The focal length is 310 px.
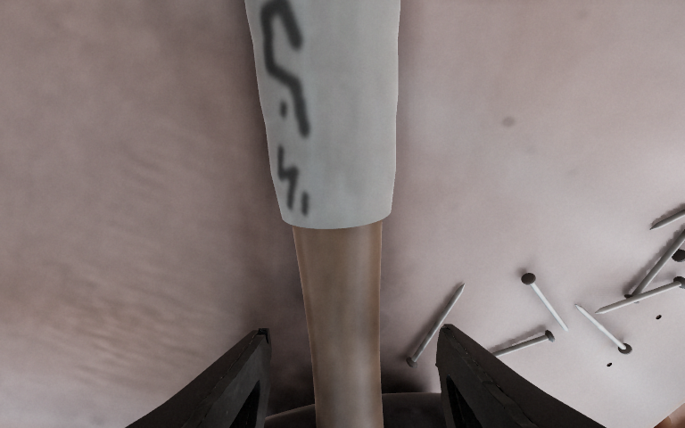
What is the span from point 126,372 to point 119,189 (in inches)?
2.70

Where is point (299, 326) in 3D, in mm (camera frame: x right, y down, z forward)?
(-15, 40, 110)

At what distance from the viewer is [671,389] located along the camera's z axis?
0.150 meters

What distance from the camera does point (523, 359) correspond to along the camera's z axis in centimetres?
13.0

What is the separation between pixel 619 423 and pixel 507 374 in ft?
0.512

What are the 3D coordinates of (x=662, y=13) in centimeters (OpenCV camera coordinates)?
(8.4, -5.3, 8.2)

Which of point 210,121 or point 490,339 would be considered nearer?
point 210,121

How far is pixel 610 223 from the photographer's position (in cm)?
10.7

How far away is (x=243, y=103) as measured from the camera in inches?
3.14

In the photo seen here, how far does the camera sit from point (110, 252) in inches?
3.61

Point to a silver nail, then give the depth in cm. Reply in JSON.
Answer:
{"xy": [644, 295], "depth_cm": 11.6}

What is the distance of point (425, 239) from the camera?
0.334 ft

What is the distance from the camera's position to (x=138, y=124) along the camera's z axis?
0.079 meters

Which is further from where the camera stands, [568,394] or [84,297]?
[568,394]

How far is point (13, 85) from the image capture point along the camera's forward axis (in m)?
0.073

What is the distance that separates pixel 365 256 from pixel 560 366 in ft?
0.403

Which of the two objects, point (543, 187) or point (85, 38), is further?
point (543, 187)

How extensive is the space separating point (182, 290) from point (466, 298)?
0.097 metres
